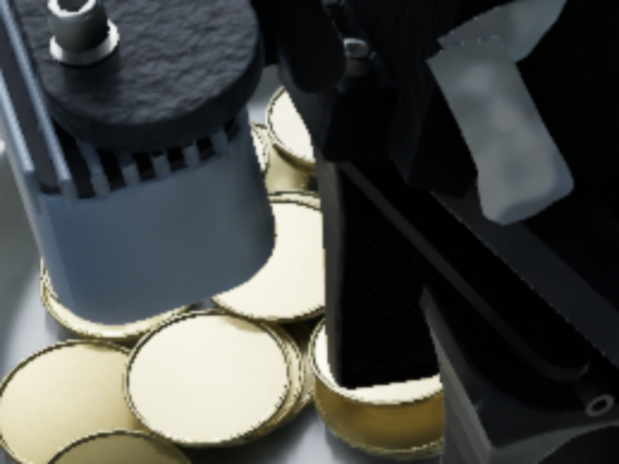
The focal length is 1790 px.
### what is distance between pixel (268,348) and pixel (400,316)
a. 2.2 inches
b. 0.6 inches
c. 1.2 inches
a

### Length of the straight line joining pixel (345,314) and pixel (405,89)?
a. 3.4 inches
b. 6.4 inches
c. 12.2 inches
a

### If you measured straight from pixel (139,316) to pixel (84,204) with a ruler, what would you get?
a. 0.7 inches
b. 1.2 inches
a

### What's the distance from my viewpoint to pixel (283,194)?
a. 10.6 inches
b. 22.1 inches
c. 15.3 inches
c

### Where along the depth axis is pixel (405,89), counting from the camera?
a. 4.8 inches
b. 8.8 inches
b

